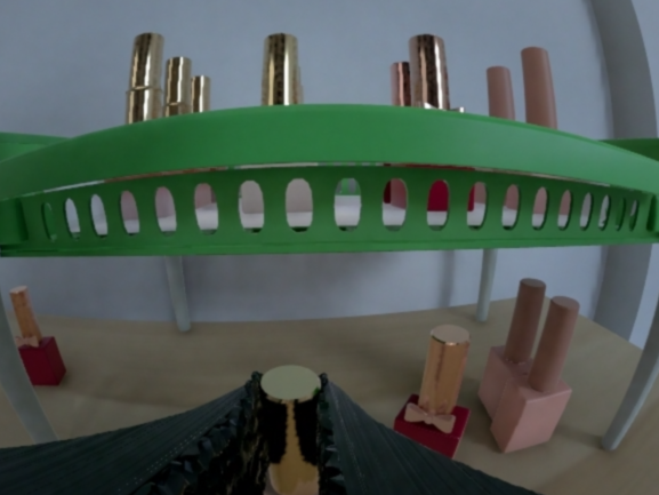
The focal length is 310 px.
Camera distance of the pink bottle at x=521, y=416?
A. 214 mm B. 412 mm C. 111 mm
C
Which one is closer to the lens, the point at x=335, y=375 or the green rack at x=214, y=138, in this image?
A. the green rack at x=214, y=138 B. the point at x=335, y=375
A
how far apart the green rack at x=214, y=138 and the pink bottle at x=521, y=416
A. 490 mm B. 282 mm C. 162 mm
C
Camera distance of the point at x=170, y=69?
A. 19 mm B. 68 mm C. 36 mm D. 128 mm
D
The point at x=38, y=197 — depth?
A. 61 mm B. 37 mm
A
In terms of distance to the camera, which is greater: the point at x=440, y=364 or the point at x=297, y=360?
A. the point at x=440, y=364 B. the point at x=297, y=360
B
How far is the point at x=105, y=53 from where the picture was taken?
A. 56 mm B. 29 mm C. 107 mm D. 207 mm
D
Please estimate how far the point at x=38, y=197 lies from the point at x=238, y=85.
A. 345 mm B. 857 mm C. 219 mm D. 544 mm
C
